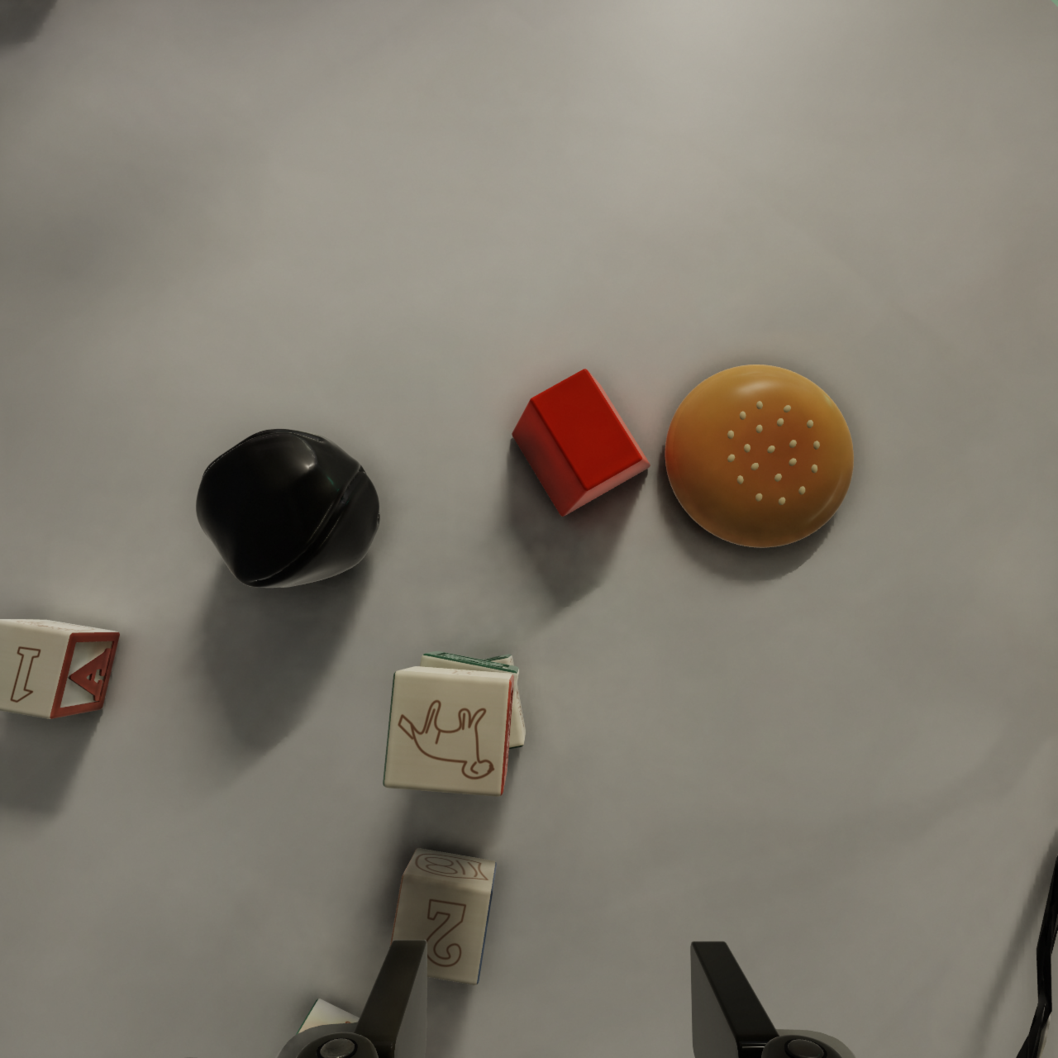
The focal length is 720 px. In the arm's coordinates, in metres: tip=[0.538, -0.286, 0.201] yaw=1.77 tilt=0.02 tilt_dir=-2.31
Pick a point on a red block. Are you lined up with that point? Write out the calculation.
Red block: pixel (571, 438)
Going straight down, the gripper lands at: (549, 827)
Error right in the image ~ 0.008 m
Error up in the image ~ 0.140 m
Image right, in the arm's axes = (cos(yaw), sin(yaw)) = (cos(1.77), sin(1.77)) = (-0.198, 0.980)
Image up, in the arm's axes = (-sin(yaw), cos(yaw)) = (-0.980, -0.198)
Move = error right * image right + error up * image up = 0.008 * (-0.198, 0.980) + 0.140 * (-0.980, -0.198) = (-0.139, -0.020) m
Target = tip + move = (0.538, -0.286) + (-0.139, -0.020) = (0.399, -0.306) m
Distance to move = sqrt((-0.139)**2 + (-0.020)**2) = 0.140 m
Lined up (within 0.02 m)? 0.140 >= 0.02, so no
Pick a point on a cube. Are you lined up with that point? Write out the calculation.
Cube: pixel (464, 886)
Going straight down, the gripper lands at: (549, 827)
Error right in the image ~ -0.029 m
Error up in the image ~ -0.011 m
Image right, in the arm's axes = (cos(yaw), sin(yaw)) = (cos(1.77), sin(1.77)) = (-0.198, 0.980)
Image up, in the arm's axes = (-sin(yaw), cos(yaw)) = (-0.980, -0.198)
Move = error right * image right + error up * image up = -0.029 * (-0.198, 0.980) + (-0.011) * (-0.980, -0.198) = (0.017, -0.026) m
Target = tip + move = (0.538, -0.286) + (0.017, -0.026) = (0.555, -0.312) m
Distance to move = sqrt(0.017**2 + (-0.026)**2) = 0.031 m
Lined up (within 0.02 m)? 0.031 >= 0.02, so no
